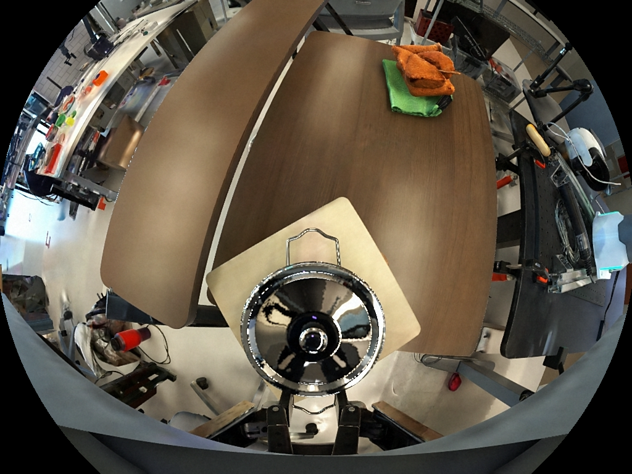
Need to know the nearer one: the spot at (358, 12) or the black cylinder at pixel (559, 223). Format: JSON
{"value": "black cylinder at pixel (559, 223)"}

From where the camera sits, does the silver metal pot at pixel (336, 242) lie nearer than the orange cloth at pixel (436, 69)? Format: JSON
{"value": true}

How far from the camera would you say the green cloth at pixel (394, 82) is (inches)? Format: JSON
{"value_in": 13.2}

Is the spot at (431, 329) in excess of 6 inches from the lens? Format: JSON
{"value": true}

